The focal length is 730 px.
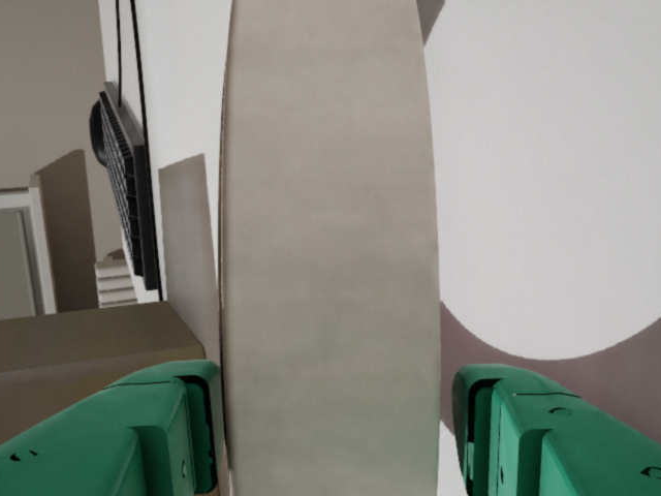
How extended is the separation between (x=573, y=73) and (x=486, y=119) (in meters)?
0.021

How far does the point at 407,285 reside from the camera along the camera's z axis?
64 millimetres

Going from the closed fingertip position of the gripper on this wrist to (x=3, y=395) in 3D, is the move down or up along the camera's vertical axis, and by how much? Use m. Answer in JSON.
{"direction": "down", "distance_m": 0.064}

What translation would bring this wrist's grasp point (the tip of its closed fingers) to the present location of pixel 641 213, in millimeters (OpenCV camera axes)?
(36, -18, 6)

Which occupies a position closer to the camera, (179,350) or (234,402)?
(234,402)

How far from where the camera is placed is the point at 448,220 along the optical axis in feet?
0.408

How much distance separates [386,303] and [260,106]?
21 millimetres

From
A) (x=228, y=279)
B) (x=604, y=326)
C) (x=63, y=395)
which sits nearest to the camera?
(x=228, y=279)

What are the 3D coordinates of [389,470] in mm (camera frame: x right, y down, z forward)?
(5, 20, 67)

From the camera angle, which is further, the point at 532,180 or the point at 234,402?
the point at 532,180

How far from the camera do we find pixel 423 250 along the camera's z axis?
0.064 metres

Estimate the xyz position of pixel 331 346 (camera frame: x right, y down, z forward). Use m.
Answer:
(0.000, 0.009, 0.064)

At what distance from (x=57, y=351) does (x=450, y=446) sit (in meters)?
0.364

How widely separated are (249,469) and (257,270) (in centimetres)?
1.8

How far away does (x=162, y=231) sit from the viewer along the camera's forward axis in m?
0.590

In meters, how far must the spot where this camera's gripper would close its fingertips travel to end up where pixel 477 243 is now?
0.051

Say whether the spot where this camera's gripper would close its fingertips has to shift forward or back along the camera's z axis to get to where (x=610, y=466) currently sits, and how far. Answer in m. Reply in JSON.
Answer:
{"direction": "back", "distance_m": 0.027}

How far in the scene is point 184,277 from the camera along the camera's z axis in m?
0.487

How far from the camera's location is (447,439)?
13.4 cm

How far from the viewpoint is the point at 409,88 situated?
0.069m

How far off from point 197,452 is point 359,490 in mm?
15

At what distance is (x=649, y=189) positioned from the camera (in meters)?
0.079

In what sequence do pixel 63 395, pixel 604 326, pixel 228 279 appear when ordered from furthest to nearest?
pixel 63 395 > pixel 604 326 > pixel 228 279

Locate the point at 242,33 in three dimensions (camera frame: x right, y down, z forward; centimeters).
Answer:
(-0.9, -2.1, 7.2)

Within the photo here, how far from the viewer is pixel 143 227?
656mm

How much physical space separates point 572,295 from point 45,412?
1.215 feet

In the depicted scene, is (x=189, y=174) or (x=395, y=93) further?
(x=189, y=174)
